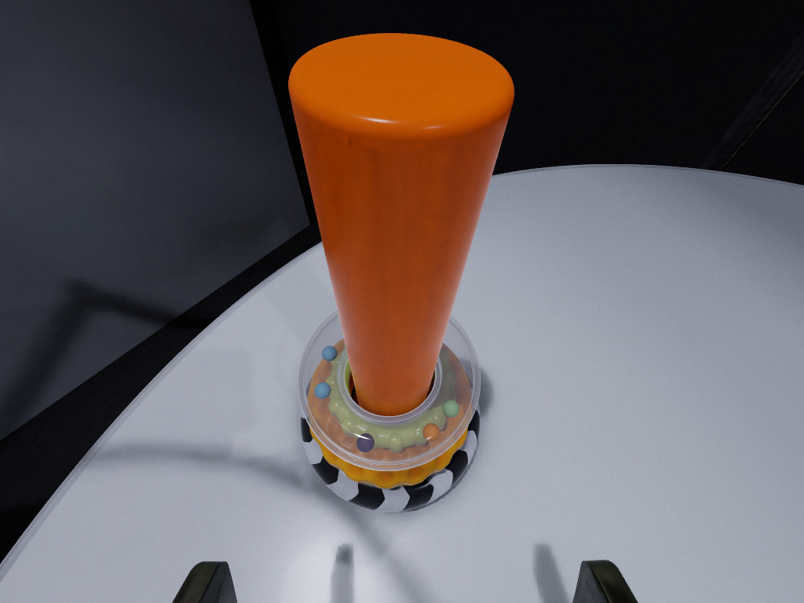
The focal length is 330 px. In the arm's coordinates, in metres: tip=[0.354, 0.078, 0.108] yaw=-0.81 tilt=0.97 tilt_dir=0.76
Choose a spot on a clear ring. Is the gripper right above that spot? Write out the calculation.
Clear ring: pixel (321, 412)
Where the gripper would land: (403, 542)
Error right in the picture ≈ -0.033 m
Error up in the picture ≈ 0.041 m
Picture right, in the arm's axes = (cos(yaw), sin(yaw)) = (cos(-0.81), sin(-0.81)) = (0.689, -0.724)
Picture up, in the arm's axes = (-sin(yaw), cos(yaw)) = (0.724, 0.689)
Move = error right * picture right + error up * picture up = -0.033 * (0.689, -0.724) + 0.041 * (0.724, 0.689) = (0.007, 0.052) m
New position = tip + move = (0.354, 0.078) + (0.007, 0.052) = (0.361, 0.130) m
Length of the move = sqrt(0.007^2 + 0.052^2) = 0.052 m
Lined up (within 0.02 m)? 0.052 >= 0.02, so no
